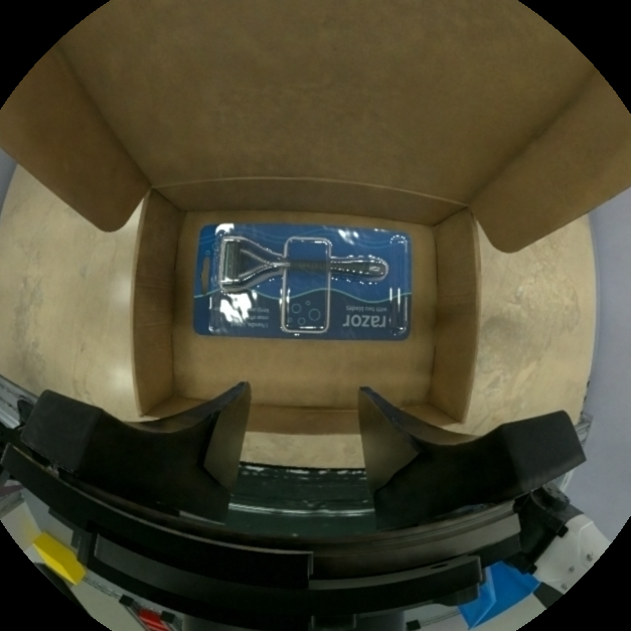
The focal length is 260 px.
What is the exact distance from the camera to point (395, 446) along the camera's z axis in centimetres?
7.7

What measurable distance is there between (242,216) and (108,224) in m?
0.127

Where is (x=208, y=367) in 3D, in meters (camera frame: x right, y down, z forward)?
(-0.099, 0.048, 0.222)

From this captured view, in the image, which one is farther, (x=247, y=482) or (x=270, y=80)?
(x=247, y=482)

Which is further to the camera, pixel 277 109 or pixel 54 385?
pixel 54 385

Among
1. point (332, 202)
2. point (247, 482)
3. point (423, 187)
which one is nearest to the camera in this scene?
point (423, 187)

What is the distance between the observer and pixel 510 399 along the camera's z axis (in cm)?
24.7

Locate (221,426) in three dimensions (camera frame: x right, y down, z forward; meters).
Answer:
(-0.036, 0.043, 0.090)

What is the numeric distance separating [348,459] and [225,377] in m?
0.147

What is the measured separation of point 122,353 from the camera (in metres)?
0.217

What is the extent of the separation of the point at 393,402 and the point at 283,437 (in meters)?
0.112

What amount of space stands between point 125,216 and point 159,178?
42mm

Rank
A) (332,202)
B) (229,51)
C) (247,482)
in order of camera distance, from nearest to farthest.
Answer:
1. (229,51)
2. (332,202)
3. (247,482)

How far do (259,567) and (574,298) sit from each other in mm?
474

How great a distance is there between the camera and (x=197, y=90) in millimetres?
83

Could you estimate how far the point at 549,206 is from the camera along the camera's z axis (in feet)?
0.300

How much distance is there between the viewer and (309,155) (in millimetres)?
141

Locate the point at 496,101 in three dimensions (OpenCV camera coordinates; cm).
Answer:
(9.2, -10.8, 7.5)

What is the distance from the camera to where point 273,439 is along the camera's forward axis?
0.228m

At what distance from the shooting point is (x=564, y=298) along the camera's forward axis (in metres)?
0.254

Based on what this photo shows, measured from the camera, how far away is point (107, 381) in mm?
215

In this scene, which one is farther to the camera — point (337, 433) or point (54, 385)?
point (54, 385)

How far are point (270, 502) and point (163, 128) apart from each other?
0.337 m
